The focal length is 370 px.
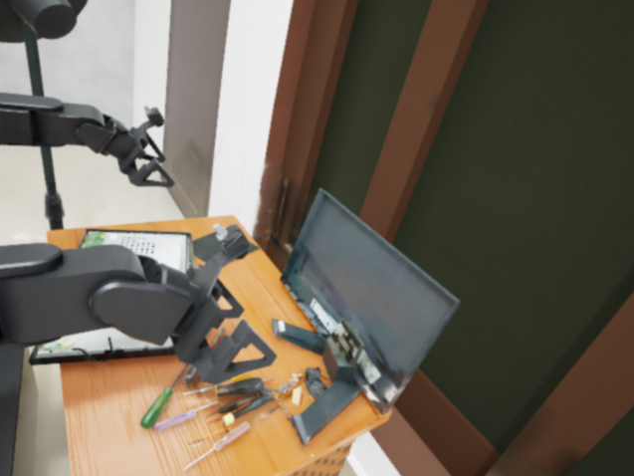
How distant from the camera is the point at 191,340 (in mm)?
372

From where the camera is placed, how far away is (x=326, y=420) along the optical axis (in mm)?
572

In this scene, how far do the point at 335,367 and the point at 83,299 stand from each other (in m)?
0.432

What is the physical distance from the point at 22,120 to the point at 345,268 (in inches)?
24.28

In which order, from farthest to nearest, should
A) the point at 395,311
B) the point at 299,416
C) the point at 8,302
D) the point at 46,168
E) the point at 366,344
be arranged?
the point at 46,168 > the point at 366,344 > the point at 395,311 > the point at 299,416 > the point at 8,302

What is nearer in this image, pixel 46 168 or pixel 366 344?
pixel 366 344

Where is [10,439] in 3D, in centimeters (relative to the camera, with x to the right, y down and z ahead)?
(-55.0, 36.3, 67.4)

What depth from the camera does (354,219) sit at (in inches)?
27.99

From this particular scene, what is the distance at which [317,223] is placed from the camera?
0.795m

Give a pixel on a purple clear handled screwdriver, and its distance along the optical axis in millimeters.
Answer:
[159,425], 524 millimeters

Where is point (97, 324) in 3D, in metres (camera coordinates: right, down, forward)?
(-0.194, 0.076, 0.332)

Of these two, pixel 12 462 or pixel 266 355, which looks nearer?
pixel 266 355

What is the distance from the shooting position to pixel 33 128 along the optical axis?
0.671 metres

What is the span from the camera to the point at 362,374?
2.153ft

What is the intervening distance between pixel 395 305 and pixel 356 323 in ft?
0.313

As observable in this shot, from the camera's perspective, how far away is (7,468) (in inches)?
25.04

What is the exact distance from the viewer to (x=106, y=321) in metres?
0.326

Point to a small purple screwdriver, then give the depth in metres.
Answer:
(230, 438), 0.530 metres

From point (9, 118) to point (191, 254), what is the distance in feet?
1.354
